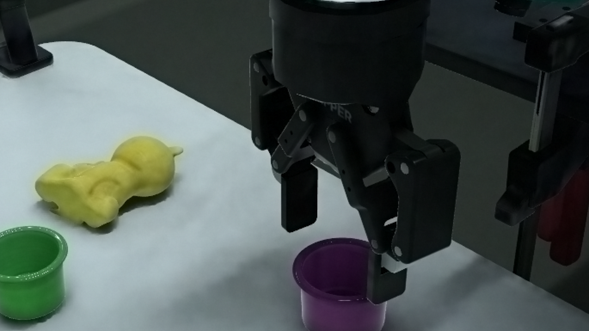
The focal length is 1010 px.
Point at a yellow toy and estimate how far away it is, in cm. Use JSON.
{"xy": [131, 169], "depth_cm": 69.3}
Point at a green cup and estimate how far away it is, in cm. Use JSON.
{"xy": [40, 289], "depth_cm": 59.8}
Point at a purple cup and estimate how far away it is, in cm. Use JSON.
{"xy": [329, 319], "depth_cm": 56.4}
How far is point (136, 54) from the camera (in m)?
2.290
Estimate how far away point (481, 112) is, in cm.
198.3
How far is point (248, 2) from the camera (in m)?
2.496
